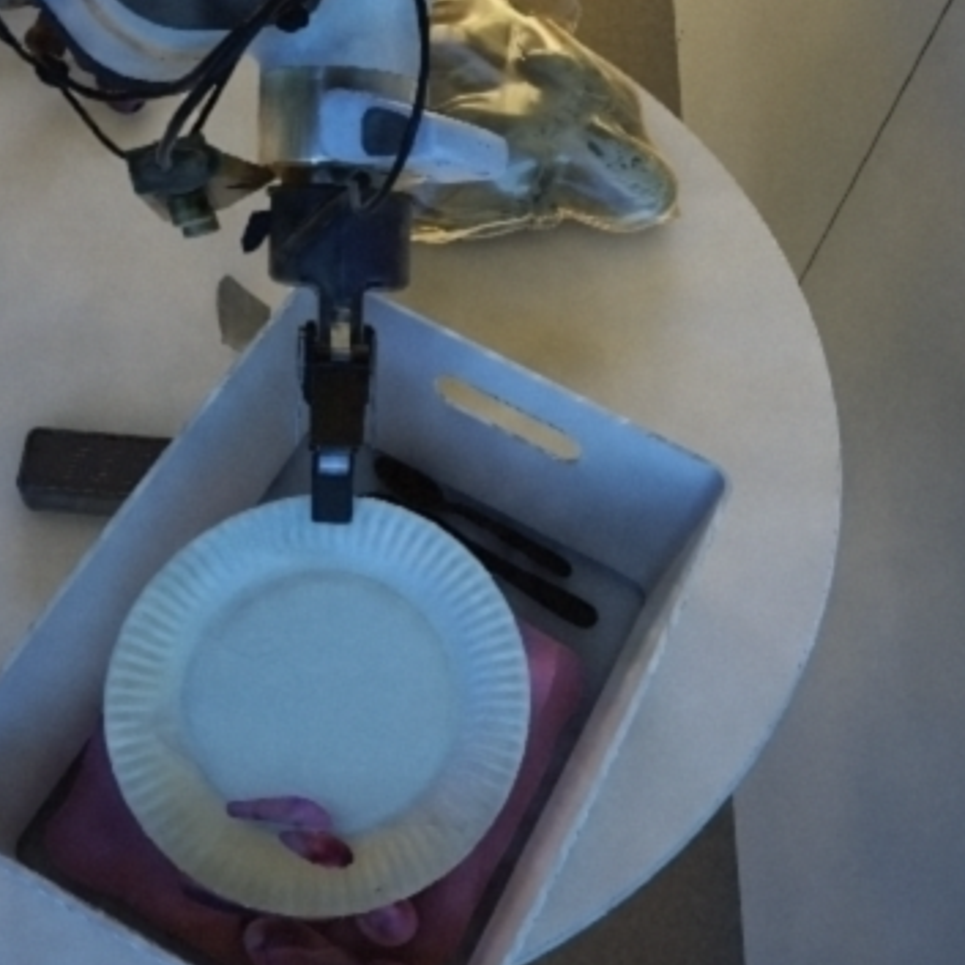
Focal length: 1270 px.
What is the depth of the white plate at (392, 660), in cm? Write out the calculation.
Physical size ≈ 22.3 cm
Edges: (167, 857), (470, 554)
Apparent size = √((470 - 167)² + (857 - 554)²) = 429 px
Distance from the camera = focal length × physical size / apparent size = 1270 × 22.3 / 429 = 66.0 cm
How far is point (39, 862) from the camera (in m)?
0.75
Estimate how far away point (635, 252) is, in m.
1.03
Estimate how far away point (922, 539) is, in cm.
136.0
